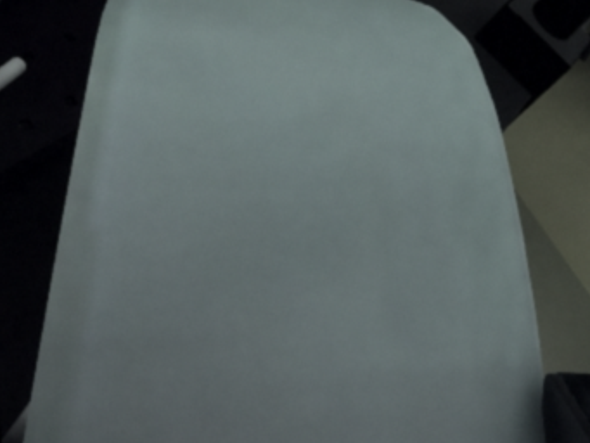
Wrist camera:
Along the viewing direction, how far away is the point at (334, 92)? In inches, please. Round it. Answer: 6 inches
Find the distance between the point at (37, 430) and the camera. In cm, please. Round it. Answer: 13 centimeters
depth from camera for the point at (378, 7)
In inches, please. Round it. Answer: 7 inches
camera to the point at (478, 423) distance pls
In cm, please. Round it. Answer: 14 centimeters
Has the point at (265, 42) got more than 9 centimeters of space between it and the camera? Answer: yes
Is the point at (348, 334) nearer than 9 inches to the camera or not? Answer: yes
